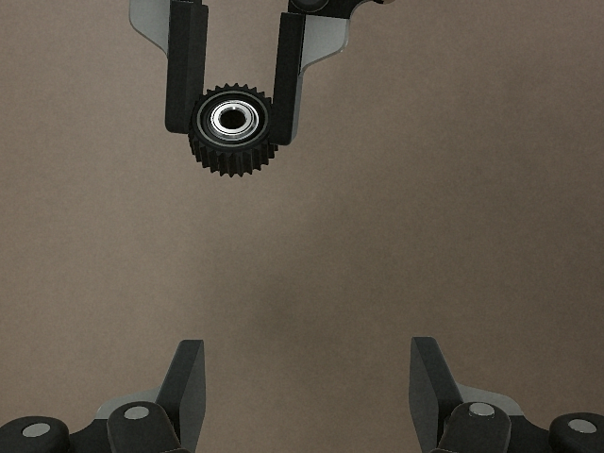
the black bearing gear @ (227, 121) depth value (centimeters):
21
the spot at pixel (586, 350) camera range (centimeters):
27
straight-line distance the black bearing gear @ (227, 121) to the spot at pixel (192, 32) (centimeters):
3
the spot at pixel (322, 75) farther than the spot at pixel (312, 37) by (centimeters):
14
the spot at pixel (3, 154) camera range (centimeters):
31
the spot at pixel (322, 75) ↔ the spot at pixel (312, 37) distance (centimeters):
14
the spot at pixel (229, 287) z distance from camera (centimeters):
28
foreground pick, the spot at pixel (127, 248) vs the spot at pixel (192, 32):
spot at pixel (192, 32)
